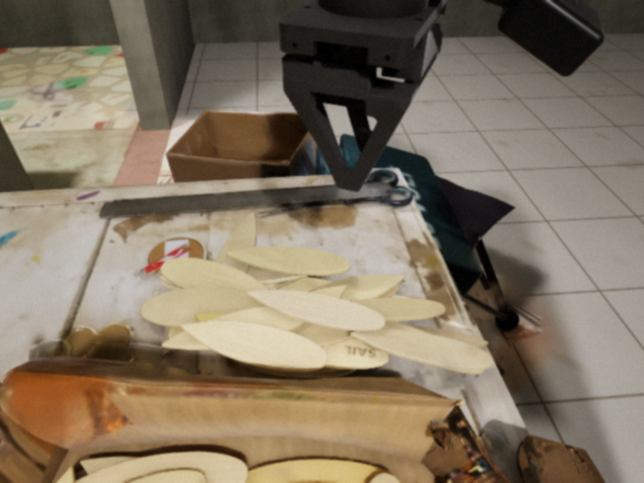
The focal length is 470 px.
depth from camera for the grey ruler at pixel (113, 206)
[A] 949 mm
[B] 512 mm
[B] 512 mm
Could you estimate how far the surface at (357, 225) is from the camera?
[A] 94 mm
[B] 164 mm
[C] 286 mm
[D] 498 mm
[D] 498 mm
depth from camera for the surface at (322, 166)
[A] 503 mm
[B] 1025 mm
[B] 1025 mm
